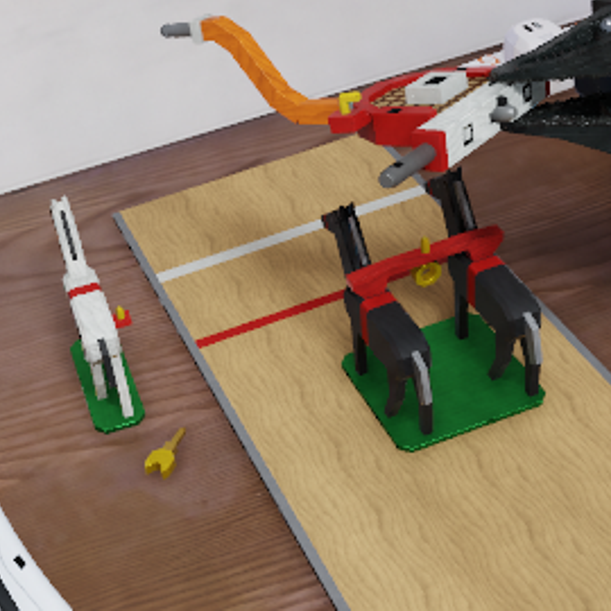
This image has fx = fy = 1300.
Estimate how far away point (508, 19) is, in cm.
126.6
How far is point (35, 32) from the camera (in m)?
1.120
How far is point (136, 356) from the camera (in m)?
0.996
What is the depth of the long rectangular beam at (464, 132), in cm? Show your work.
Physical span ≈ 2.5 cm
Endpoints: (447, 108), (475, 147)
Span in pixels = √((475 - 447)² + (147 - 108)²) = 48 px
Depth = focal length · physical span / span in pixels = 1300 · 2.5 / 48 = 67.7 cm
